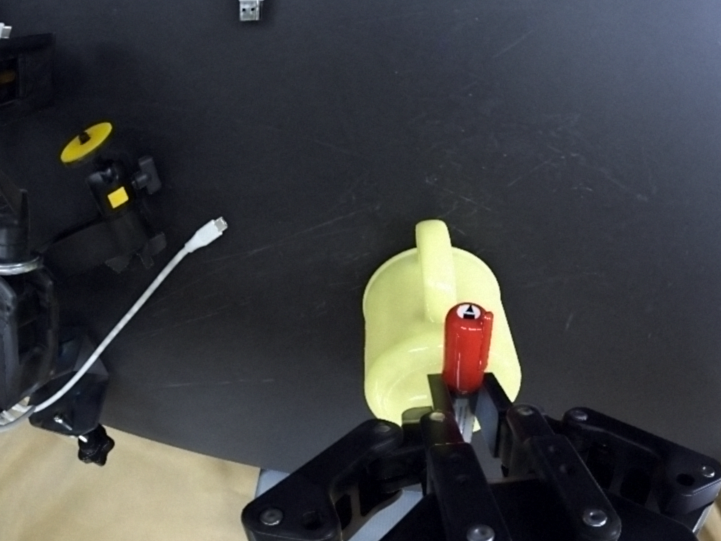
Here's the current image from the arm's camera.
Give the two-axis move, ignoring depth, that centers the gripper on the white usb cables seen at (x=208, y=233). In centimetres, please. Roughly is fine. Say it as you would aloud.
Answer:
Left fifteen centimetres and up seven centimetres
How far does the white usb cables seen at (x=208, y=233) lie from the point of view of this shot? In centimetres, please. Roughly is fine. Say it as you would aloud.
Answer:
Twenty-three centimetres
